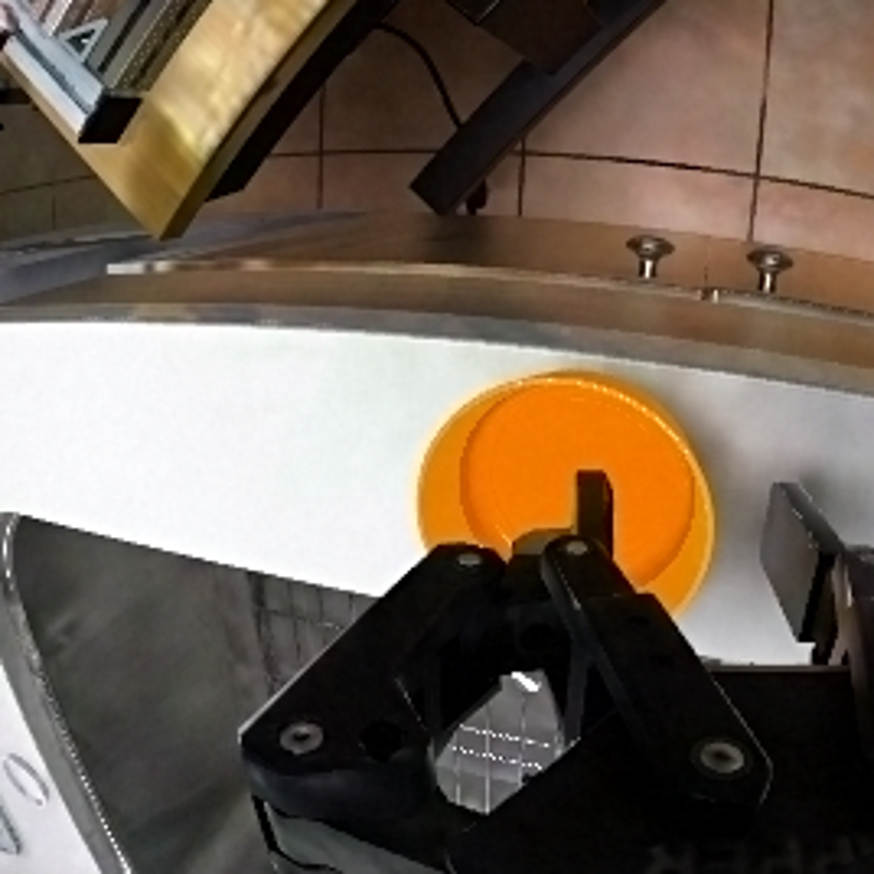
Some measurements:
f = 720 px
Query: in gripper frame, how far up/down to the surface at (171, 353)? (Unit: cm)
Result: 2.9 up
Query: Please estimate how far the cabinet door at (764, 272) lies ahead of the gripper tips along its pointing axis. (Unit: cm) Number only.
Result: 29.4
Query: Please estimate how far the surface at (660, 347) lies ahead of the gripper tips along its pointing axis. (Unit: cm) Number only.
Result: 4.5
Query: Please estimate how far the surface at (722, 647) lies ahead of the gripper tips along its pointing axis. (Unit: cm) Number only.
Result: 2.2
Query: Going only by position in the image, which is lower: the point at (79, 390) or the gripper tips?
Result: the gripper tips
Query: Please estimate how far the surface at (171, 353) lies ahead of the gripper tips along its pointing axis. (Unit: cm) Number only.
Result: 5.9
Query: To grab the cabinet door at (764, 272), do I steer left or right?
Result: right
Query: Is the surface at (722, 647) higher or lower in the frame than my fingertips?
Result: lower
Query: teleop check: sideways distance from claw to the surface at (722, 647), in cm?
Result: 2.1 to the right
